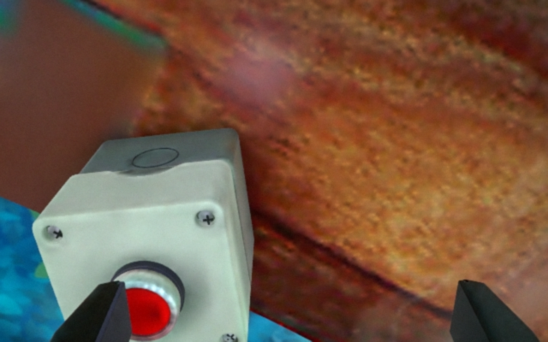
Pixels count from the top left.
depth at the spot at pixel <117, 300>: 14.5 centimeters
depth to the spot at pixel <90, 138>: 26.4 centimeters
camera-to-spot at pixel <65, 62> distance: 24.8 centimeters
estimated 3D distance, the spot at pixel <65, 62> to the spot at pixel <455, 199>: 21.0 centimeters
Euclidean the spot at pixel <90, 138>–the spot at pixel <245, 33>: 9.5 centimeters
